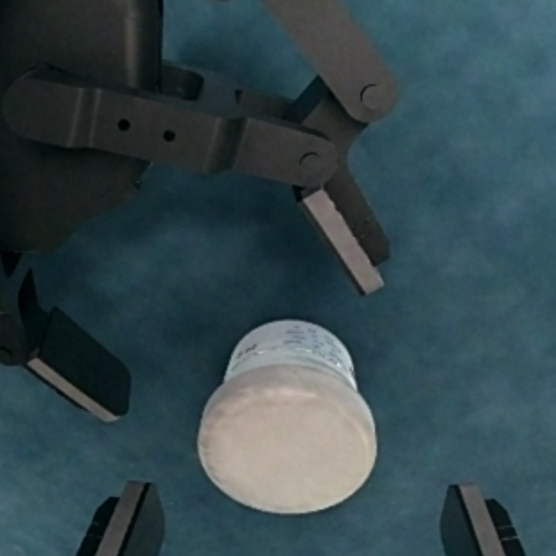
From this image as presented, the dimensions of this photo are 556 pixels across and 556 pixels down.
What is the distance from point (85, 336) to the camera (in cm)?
15.1

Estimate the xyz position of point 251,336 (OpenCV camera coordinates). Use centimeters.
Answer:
(-0.9, 2.1, 17.4)

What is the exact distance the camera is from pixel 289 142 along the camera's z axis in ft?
0.32

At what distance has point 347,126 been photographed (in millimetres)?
101

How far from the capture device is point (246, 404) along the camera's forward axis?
133mm

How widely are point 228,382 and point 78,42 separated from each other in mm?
101

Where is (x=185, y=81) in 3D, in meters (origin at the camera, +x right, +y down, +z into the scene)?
(-0.023, -0.047, 0.108)

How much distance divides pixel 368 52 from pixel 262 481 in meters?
0.12

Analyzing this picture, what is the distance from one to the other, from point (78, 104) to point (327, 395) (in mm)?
97

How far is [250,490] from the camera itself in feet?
0.48

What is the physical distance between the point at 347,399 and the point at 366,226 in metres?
0.05

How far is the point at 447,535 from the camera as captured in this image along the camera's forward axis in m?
0.12

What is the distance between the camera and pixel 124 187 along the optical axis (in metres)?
0.10

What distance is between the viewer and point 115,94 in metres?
0.08

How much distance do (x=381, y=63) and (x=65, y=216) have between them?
0.08 m

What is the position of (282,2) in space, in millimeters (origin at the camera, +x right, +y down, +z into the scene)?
(0, -50, 78)

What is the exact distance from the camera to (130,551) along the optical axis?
0.10m
